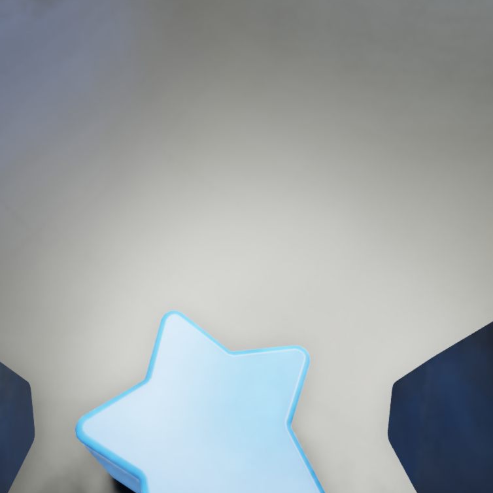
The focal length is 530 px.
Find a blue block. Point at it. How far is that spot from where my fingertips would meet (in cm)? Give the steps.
Where the fingertips would meet: pixel (211, 408), depth ≈ 9.8 cm
Blue block: pixel (221, 427), depth ≈ 8.9 cm
Forward = object depth - fingertip depth = 8.9 - 9.8 = -0.9 cm
Right of the fingertips ≈ 0.2 cm
Down from the fingertips ≈ 0.1 cm
Straight-line distance = sqrt(forward^2 + right^2 + down^2) = sqrt((-0.9)^2 + 0.2^2 + 0.1^2) = 0.9 cm
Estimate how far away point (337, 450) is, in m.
0.125
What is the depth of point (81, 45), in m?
0.204
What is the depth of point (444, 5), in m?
0.218
